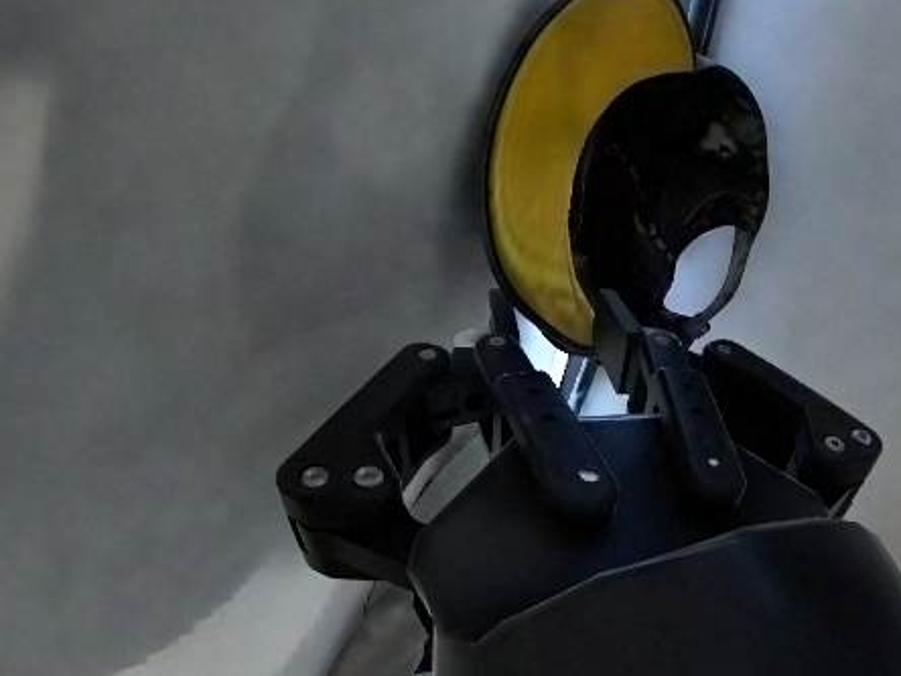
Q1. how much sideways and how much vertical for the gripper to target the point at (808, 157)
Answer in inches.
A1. 8.1 right and 2.5 up

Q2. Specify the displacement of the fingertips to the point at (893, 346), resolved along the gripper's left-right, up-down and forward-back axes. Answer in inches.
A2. 12.9 right, 2.7 down and 3.4 forward

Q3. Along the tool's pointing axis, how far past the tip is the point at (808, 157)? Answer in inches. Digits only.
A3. 4.8

